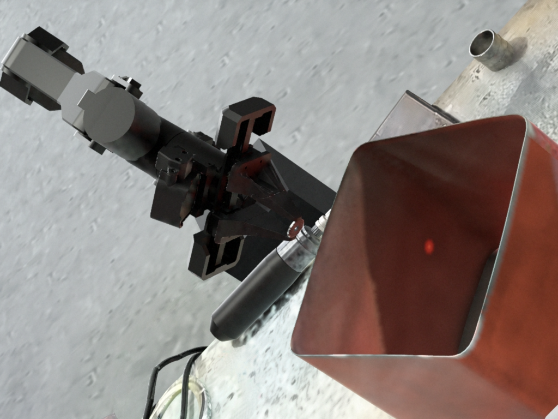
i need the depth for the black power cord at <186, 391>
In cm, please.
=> 202
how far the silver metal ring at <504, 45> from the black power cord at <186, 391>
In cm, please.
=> 57
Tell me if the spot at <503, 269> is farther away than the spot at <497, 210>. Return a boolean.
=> false
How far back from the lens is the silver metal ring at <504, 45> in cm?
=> 188
